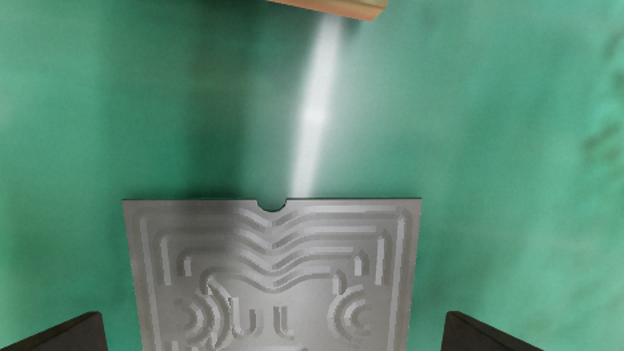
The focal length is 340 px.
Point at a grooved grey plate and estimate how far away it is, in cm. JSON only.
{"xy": [296, 286], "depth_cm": 9.7}
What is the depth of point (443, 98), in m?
0.085
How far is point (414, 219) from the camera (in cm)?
9.2
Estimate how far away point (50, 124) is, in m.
0.088
